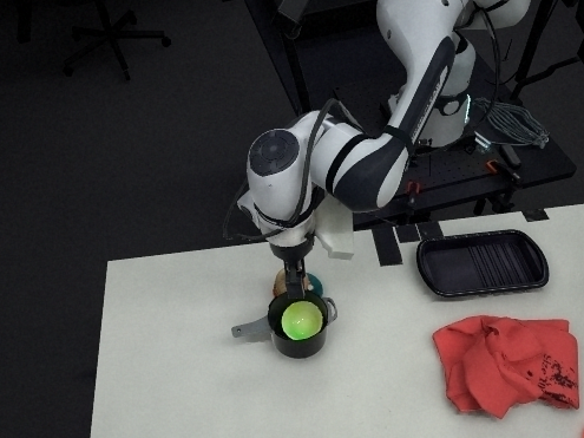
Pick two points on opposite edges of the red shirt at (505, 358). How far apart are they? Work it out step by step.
Physical size ≈ 18.0 cm
Opposite edges: (504, 316), (507, 411)
Size in the image = √((507 - 504)² + (411 - 316)²) = 95 px
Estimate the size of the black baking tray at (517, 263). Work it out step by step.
Physical size ≈ 25.9 cm
Opposite edges: (418, 270), (545, 256)
Size in the image = √((545 - 418)² + (270 - 256)²) = 128 px
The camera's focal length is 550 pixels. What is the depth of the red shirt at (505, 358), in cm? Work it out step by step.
Distance from the camera = focal length · physical size / size in the image = 550 · 18.0 / 95 = 104.2 cm
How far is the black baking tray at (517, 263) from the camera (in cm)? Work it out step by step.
Distance from the camera = focal length · physical size / size in the image = 550 · 25.9 / 128 = 111.3 cm
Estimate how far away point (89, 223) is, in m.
2.449
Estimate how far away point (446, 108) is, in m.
1.278
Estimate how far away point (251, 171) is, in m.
0.739
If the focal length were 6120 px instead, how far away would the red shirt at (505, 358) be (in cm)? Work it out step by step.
Distance from the camera = focal length · physical size / size in the image = 6120 · 18.0 / 95 = 1159.6 cm
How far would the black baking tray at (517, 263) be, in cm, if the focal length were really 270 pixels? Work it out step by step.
Distance from the camera = focal length · physical size / size in the image = 270 · 25.9 / 128 = 54.6 cm
